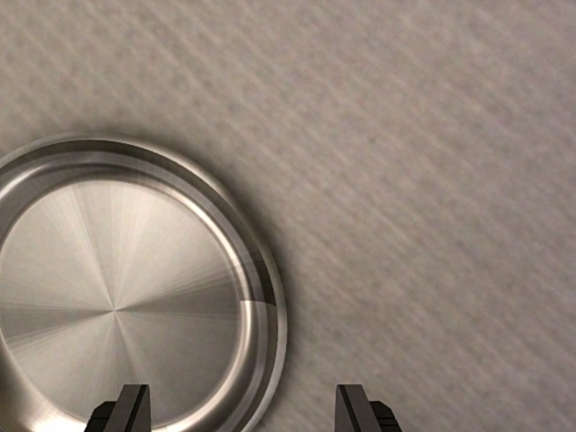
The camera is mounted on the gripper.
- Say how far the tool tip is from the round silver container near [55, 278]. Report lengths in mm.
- ~114 millimeters
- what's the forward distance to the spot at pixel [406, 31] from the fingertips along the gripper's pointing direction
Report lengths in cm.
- ~6.2 centimeters
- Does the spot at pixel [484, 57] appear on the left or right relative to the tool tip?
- right
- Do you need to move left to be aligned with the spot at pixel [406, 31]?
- no
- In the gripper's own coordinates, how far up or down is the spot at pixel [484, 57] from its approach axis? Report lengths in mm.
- 101 millimeters up
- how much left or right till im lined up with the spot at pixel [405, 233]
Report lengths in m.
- 0.058 meters right
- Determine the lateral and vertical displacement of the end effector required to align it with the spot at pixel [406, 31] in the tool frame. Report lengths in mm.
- 54 millimeters right, then 110 millimeters up
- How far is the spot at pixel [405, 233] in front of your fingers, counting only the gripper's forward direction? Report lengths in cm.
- ~6.0 centimeters
